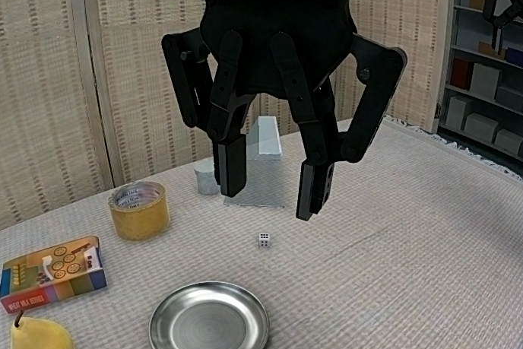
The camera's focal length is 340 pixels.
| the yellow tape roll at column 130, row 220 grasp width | 9.2 cm |
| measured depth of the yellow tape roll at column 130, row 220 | 50.1 cm |
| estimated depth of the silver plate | 37.4 cm |
